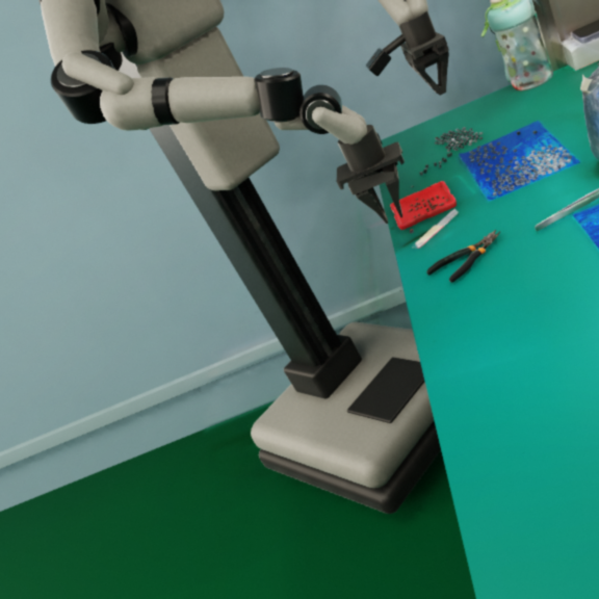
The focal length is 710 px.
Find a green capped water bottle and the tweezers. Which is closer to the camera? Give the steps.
Green capped water bottle: pixel (531, 68), depth ≈ 140.0 cm
Tweezers: pixel (558, 215), depth ≈ 96.0 cm
Compare the depths: 96.0 < 140.0
Closer: tweezers
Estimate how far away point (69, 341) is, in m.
2.08
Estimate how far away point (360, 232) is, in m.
2.01
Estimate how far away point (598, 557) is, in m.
0.53
